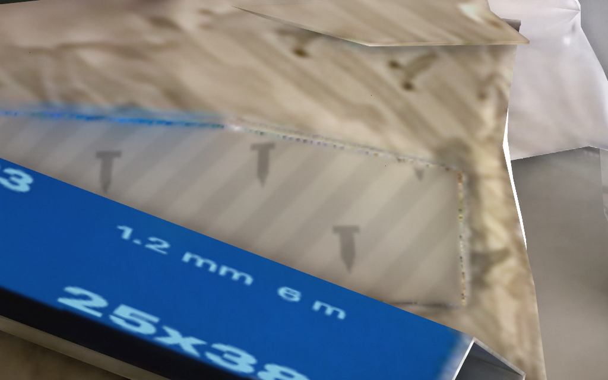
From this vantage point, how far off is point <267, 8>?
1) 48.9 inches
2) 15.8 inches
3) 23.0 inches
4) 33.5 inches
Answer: 3
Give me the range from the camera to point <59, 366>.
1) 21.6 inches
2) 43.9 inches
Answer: 1
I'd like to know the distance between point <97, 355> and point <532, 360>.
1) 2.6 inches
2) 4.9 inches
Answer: 2
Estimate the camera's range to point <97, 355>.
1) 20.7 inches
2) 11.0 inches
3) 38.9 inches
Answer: 1
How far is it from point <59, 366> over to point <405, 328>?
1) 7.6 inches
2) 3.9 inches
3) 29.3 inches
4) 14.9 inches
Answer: 2
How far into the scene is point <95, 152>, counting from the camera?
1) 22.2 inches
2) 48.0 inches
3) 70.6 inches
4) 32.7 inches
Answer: 1
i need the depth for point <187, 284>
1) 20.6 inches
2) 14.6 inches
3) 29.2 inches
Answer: 1
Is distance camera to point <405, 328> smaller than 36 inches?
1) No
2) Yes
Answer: 2
